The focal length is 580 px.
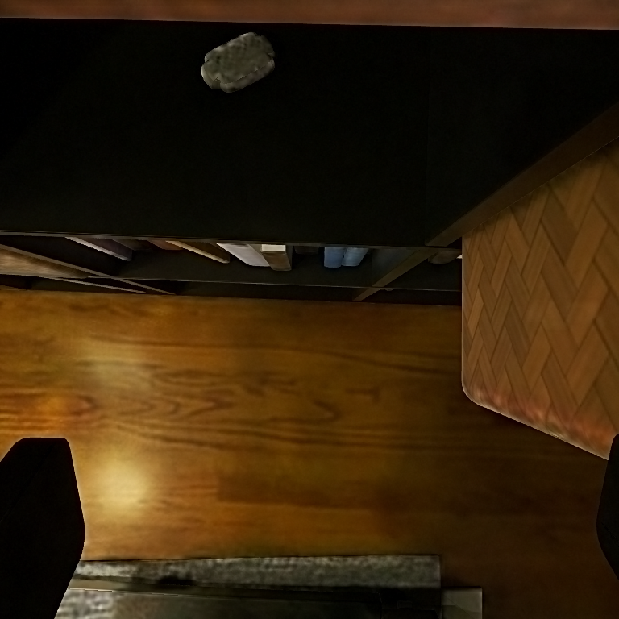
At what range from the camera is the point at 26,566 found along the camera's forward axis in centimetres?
7.2

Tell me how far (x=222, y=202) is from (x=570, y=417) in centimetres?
26.6

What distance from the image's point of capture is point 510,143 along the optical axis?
9.05 inches

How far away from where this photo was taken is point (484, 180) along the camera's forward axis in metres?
0.263

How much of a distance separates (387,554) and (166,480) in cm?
45.5

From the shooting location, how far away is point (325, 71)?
40.7 centimetres

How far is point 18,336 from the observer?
3.745 feet

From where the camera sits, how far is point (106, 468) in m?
1.132

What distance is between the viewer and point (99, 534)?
3.700 feet

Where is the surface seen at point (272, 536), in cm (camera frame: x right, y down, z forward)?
(-7.2, 44.3, 112.7)

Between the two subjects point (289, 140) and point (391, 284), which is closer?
point (289, 140)

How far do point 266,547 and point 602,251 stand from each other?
1055 mm

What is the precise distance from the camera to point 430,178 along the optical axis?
0.388 metres

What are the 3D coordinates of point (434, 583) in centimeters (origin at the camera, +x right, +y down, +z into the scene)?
(24.2, 53.0, 111.3)

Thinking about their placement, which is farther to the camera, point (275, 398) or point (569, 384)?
point (275, 398)

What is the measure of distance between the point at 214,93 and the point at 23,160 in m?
0.142

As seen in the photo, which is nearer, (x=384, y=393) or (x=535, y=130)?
(x=535, y=130)

